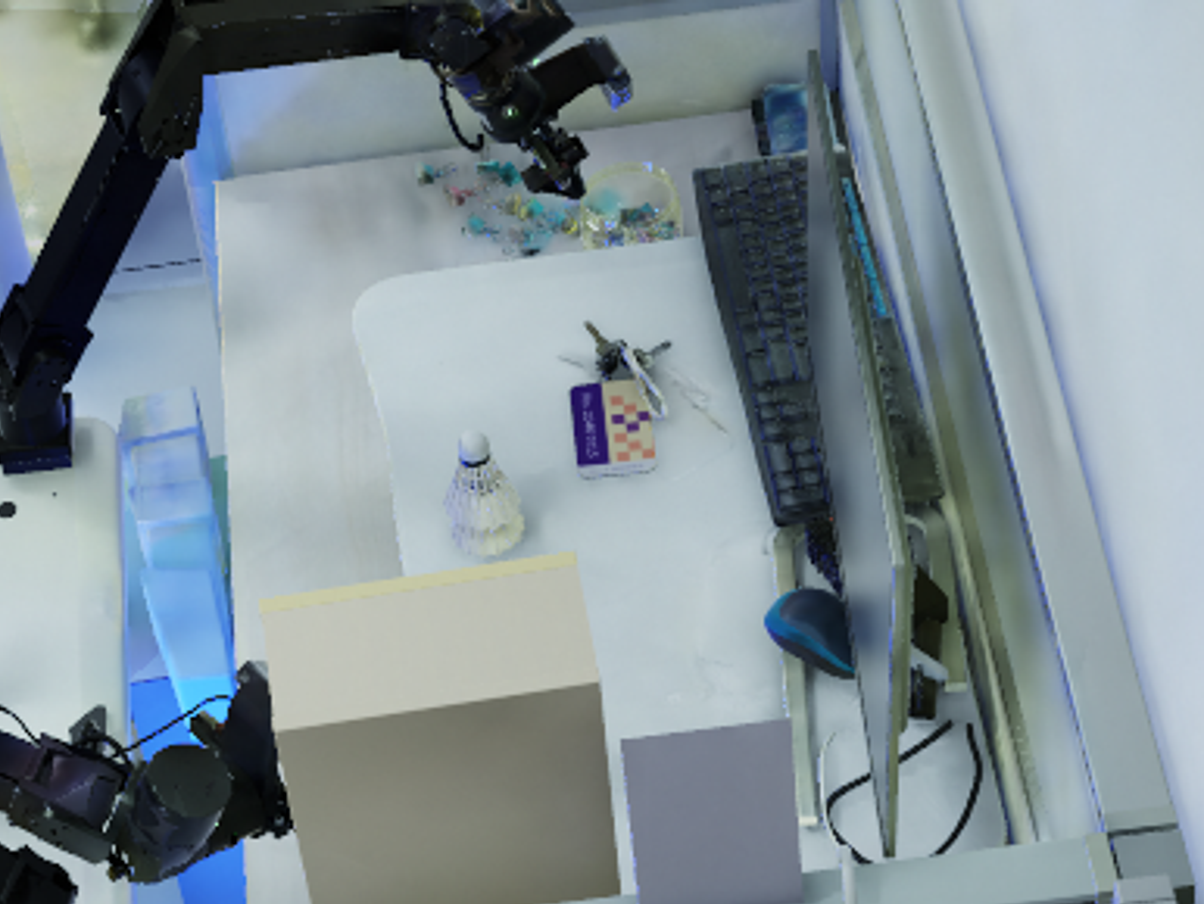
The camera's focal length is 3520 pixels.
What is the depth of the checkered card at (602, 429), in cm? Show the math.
True size ≈ 6.5 cm
Opposite edges: (574, 432), (651, 424)
Size in the image = √((651 - 574)² + (432 - 424)²) = 77 px
Depth = focal length · true size / size in the image = 3520 · 6.5 / 77 = 297.1 cm
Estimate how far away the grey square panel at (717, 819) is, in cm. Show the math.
True size ≈ 10.1 cm
Opposite edges: (630, 829), (797, 811)
Size in the image = √((797 - 630)² + (829 - 811)²) = 168 px
Depth = focal length · true size / size in the image = 3520 · 10.1 / 168 = 211.6 cm
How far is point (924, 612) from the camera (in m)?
2.758
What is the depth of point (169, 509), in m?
3.386
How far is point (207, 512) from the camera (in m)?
3.378
